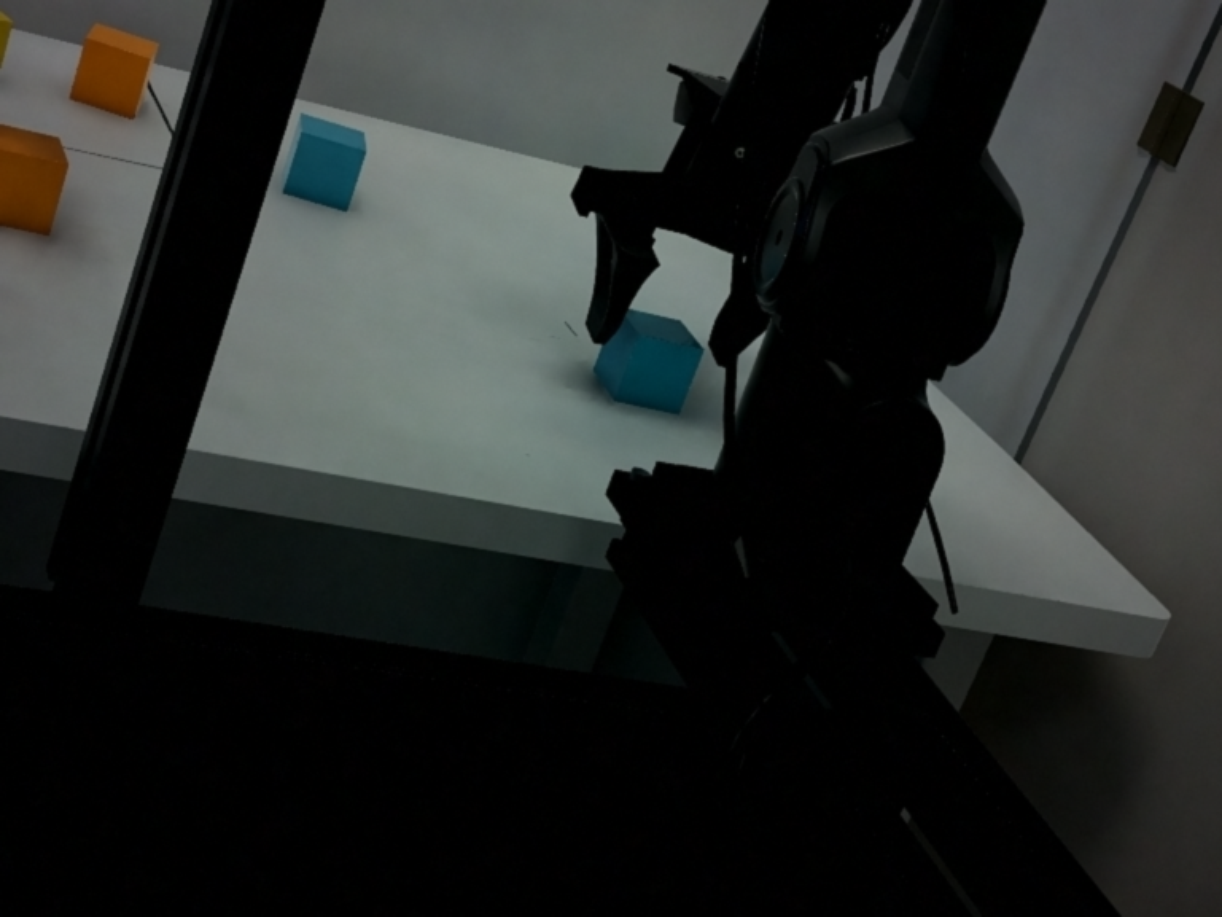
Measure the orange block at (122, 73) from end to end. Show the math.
Physical size ≈ 4.2 cm
Edge pixels: (79, 60), (147, 82)
Apparent size = √((147 - 79)² + (82 - 60)²) = 71 px
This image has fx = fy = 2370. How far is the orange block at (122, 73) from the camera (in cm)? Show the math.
Depth = focal length × physical size / apparent size = 2370 × 4.2 / 71 = 140.2 cm
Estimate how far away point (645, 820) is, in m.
0.865
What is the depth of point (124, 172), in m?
1.344
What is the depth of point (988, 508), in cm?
133.5
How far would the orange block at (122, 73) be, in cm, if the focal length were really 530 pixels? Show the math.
Depth = focal length × physical size / apparent size = 530 × 4.2 / 71 = 31.4 cm
